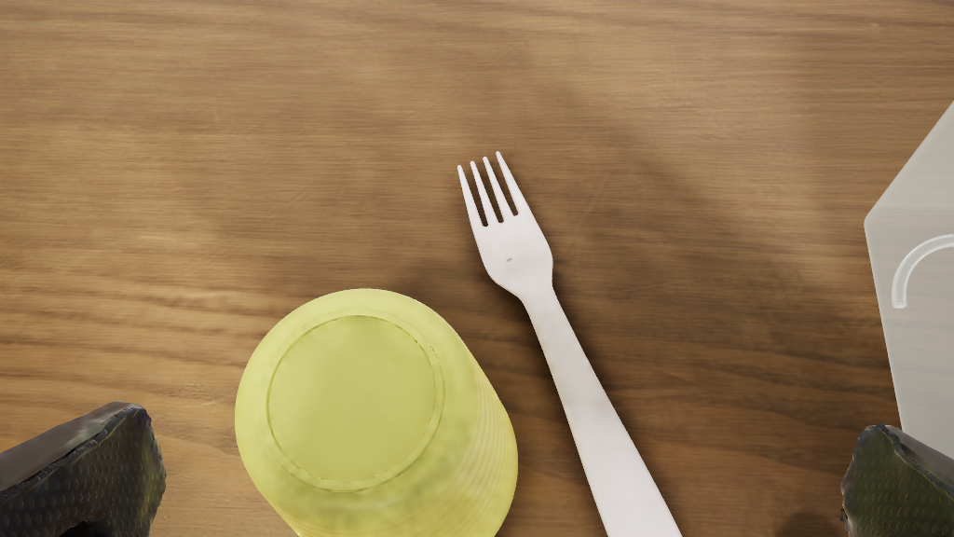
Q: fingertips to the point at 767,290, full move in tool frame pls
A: right: 95mm, down: 69mm, forward: 155mm
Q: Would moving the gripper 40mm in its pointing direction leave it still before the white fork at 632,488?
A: yes
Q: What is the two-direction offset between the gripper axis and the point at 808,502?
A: right: 98mm, down: 111mm
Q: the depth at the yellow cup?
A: roughly 164mm
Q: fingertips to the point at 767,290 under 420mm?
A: yes
